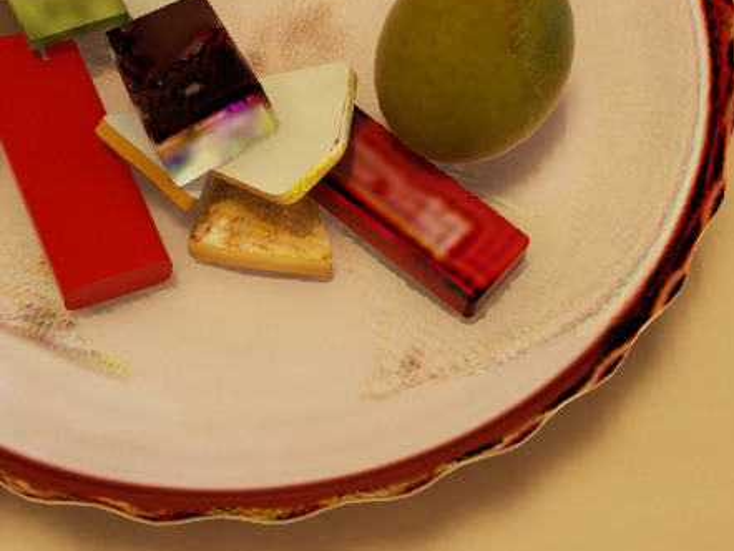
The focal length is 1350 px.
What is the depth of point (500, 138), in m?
0.312
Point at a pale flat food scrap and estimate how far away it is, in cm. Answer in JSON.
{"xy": [318, 133], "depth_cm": 30.9}
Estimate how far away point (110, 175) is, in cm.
31.1
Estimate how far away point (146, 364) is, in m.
0.308
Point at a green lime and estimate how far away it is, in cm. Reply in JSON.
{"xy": [490, 50], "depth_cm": 29.6}
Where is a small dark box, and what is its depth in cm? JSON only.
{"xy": [211, 82], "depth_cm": 30.7}
